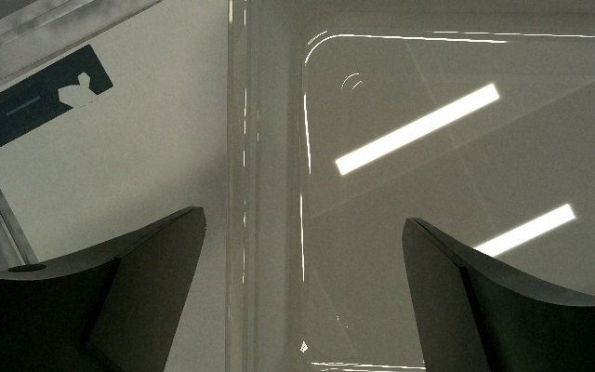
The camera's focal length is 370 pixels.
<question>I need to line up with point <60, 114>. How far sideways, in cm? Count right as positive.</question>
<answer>-17.8</answer>
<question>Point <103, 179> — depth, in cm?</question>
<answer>27.2</answer>
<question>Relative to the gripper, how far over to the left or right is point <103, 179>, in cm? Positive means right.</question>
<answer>-14.6</answer>
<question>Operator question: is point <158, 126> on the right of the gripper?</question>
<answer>Nope.</answer>
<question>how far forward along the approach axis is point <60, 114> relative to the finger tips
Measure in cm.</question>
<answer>11.9</answer>
